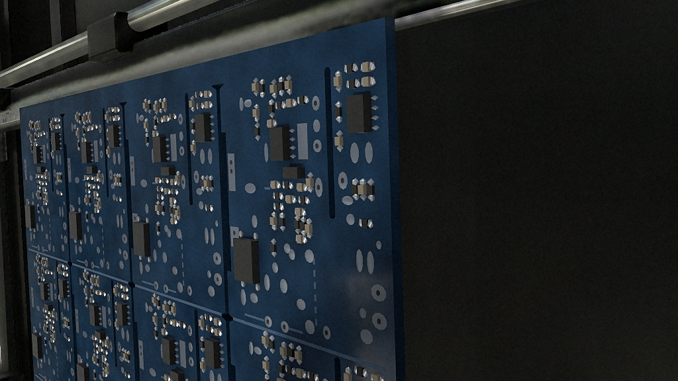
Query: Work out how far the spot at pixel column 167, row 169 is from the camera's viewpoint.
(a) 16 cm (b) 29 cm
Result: a
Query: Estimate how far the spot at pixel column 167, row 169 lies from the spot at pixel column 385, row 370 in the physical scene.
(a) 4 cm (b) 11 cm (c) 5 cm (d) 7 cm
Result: d
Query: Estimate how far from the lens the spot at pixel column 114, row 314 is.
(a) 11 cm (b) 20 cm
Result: b
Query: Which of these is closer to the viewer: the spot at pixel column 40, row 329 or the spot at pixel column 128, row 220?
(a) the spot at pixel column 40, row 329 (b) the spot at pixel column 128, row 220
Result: b
